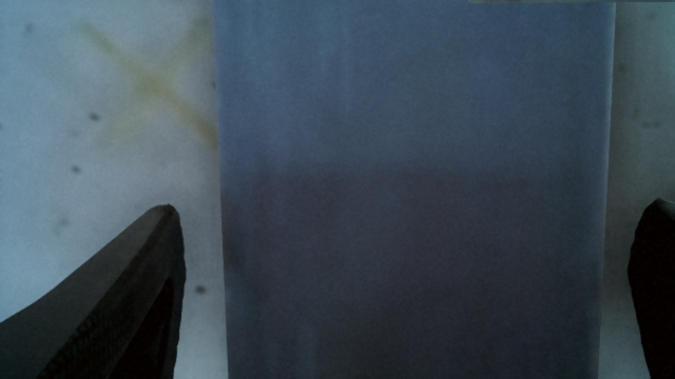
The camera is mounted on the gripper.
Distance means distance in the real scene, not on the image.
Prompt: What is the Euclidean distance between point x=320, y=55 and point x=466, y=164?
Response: 25 mm.

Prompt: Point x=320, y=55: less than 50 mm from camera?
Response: Nope.

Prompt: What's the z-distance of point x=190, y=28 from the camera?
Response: 128 mm.

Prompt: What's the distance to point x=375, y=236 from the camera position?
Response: 96 mm.

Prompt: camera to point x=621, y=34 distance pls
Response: 126 mm.

